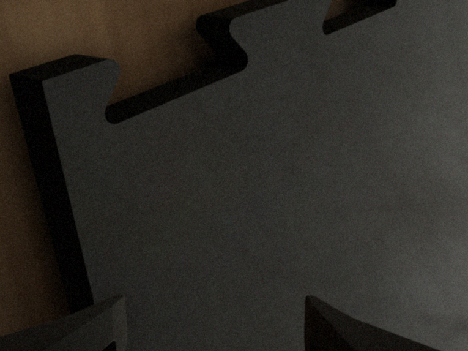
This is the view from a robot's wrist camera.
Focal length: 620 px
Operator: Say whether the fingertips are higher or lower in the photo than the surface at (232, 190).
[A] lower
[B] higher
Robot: A
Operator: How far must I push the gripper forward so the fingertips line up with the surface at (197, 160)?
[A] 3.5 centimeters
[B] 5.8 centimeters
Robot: B
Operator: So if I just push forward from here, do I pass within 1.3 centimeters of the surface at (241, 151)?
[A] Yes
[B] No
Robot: B
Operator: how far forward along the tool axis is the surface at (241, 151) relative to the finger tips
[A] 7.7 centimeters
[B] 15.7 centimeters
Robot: A
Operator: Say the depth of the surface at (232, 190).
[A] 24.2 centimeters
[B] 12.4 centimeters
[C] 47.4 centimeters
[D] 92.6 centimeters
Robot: A
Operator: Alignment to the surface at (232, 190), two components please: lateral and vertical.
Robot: 0.4 centimeters to the right, 1.1 centimeters up.
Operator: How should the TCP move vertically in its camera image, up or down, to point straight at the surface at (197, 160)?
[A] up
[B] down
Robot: A
